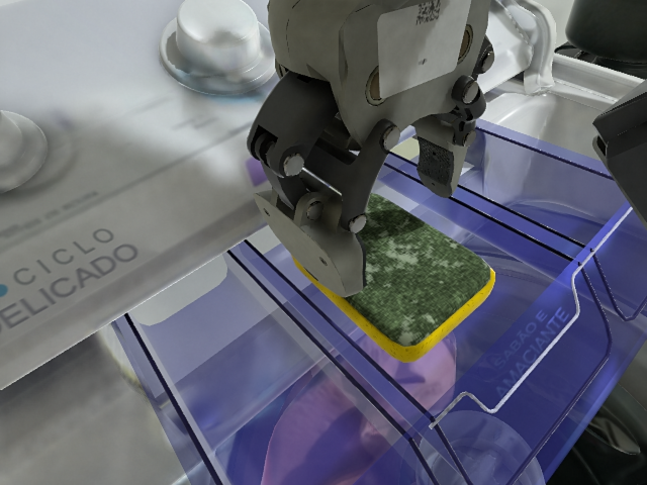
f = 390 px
Query: Need to know the nearer one: the point at <38, 370> or the point at <274, 204>.
[a] the point at <274, 204>
[b] the point at <38, 370>
Result: a
Query: From the camera's viewpoint, is the point at <585, 8> closer in than the point at <39, 161>?
[a] Yes
[b] No
Result: b
Query: Is the gap between the camera and the point at <83, 243> smaller than 380 millimeters?
[a] Yes
[b] No
Result: a
Query: Please compute the straight-line distance between the point at <83, 243> and the point at <1, 302>.
[a] 93 millimeters
[b] 38 millimeters
[c] 59 millimeters
[d] 147 millimeters
Result: b
Query: Work out how far the point at <1, 302> is from the camera's viewpoint.
[a] 578 millimeters
[b] 159 millimeters
[c] 244 millimeters
[d] 376 millimeters
Result: b
Query: distance camera the point at <340, 298>
[a] 935 millimeters
[b] 437 millimeters
[c] 96 millimeters
[d] 205 millimeters
Result: d
Query: How far off is the point at <340, 298> from the point at <274, 204>?
[a] 106 millimeters
[b] 73 millimeters
Result: b
